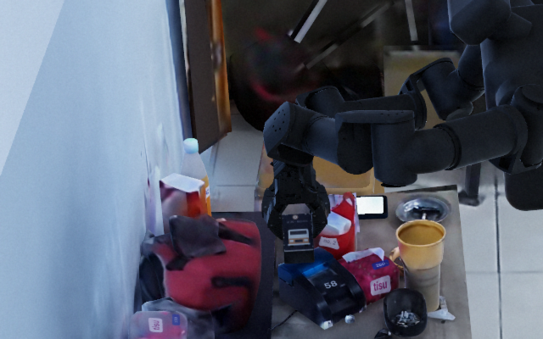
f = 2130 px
The camera depth at the dark box at (302,257) is 4.2 metres.
The camera depth at the receipt printer at (317,284) is 4.2 metres.
The camera depth at pixel (427,248) is 4.1 metres.
The camera depth at the black ashtray at (414,310) is 4.2 metres.
